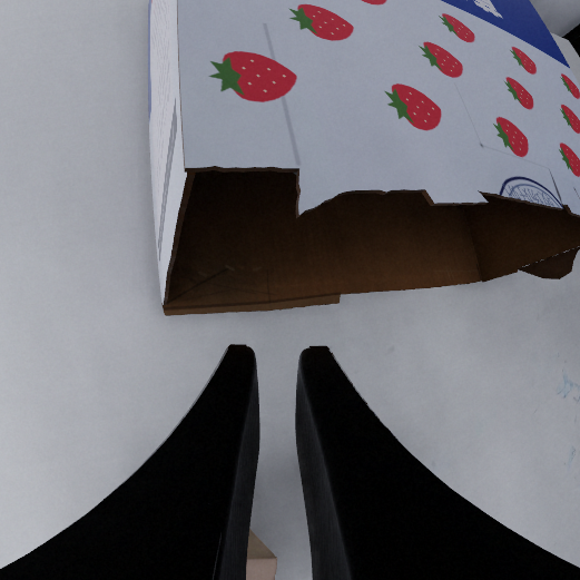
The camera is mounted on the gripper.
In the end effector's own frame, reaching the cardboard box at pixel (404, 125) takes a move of 3.4 cm right, 5.2 cm up and 4.0 cm forward.
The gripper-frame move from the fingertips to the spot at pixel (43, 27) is 15.4 cm left, 12.6 cm up and 19.5 cm forward.
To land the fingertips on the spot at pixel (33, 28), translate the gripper 16.0 cm left, 12.6 cm up and 19.3 cm forward.
